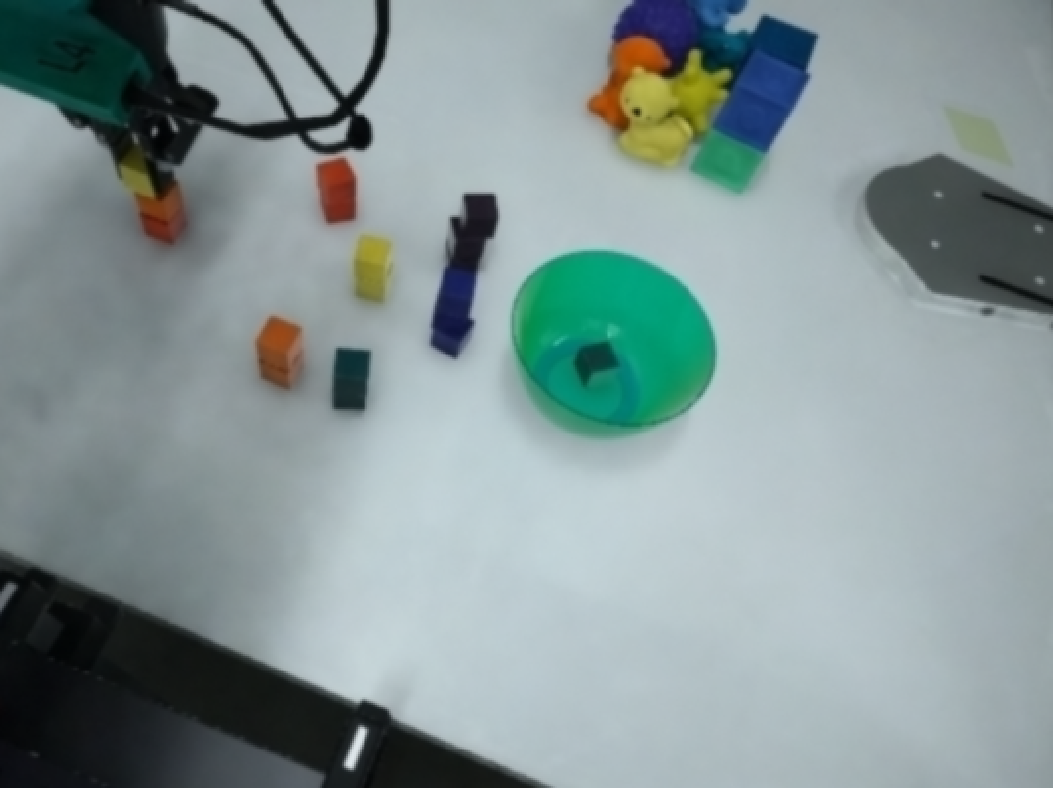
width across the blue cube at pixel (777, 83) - 5 centimeters
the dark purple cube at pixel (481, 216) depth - 62 centimeters
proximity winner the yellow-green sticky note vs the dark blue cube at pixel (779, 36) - the dark blue cube
